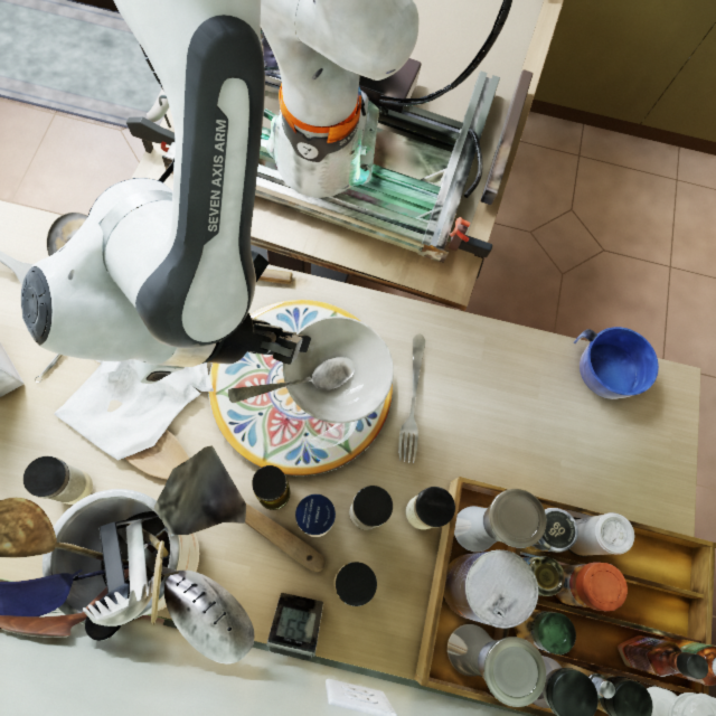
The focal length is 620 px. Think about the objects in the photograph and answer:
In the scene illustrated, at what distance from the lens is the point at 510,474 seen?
90.7 centimetres

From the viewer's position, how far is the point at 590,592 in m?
0.743

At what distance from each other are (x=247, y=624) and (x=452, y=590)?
0.948 ft

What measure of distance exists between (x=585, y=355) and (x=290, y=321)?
17.74 inches

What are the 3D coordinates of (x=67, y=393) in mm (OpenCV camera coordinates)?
(-421, 51, 898)

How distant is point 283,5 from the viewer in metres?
0.723

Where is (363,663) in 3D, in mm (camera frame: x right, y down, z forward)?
(7, 401, 812)

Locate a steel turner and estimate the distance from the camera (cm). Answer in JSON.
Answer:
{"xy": [201, 495], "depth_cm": 63.6}

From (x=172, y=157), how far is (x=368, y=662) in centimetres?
84.4

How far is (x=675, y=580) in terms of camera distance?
0.866 meters

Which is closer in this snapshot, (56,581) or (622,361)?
(56,581)

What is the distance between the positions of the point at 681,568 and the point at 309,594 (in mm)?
523

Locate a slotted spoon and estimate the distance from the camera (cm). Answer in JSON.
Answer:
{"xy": [232, 631], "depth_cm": 58.6}

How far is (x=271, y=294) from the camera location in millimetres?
972

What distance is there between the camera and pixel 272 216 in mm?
1084

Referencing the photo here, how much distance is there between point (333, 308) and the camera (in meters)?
0.953

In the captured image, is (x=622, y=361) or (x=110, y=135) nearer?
(x=622, y=361)

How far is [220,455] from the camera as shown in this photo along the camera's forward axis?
88.5 centimetres

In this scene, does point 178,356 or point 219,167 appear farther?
point 178,356

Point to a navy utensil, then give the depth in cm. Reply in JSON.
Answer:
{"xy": [39, 601], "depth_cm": 60.6}
